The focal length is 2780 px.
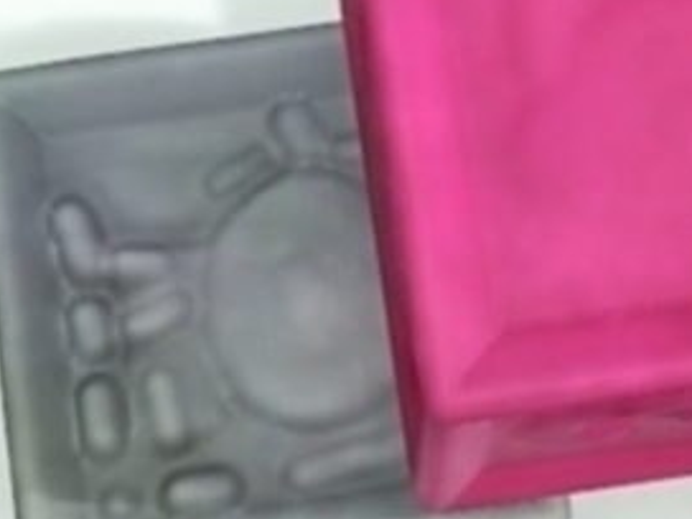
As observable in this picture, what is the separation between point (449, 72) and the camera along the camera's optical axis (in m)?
0.227

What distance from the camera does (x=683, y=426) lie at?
258 mm

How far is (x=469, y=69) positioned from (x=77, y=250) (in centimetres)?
6.5

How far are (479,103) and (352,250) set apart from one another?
5.4cm

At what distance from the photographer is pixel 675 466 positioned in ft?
0.877

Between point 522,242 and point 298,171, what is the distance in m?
0.061

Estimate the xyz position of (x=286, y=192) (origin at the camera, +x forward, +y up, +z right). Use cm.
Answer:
(28.0, 0.7, -0.6)

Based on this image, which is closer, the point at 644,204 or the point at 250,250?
the point at 644,204

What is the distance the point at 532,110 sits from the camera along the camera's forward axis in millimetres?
226

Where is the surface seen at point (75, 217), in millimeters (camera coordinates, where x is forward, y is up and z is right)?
(279, 4, -27)

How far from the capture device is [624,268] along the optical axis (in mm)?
224

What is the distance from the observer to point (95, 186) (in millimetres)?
282

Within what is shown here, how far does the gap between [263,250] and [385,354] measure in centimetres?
1.6

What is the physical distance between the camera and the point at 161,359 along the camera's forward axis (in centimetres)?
27.6

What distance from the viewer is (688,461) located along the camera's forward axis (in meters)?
0.267

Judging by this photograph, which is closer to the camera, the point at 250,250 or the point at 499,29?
the point at 499,29
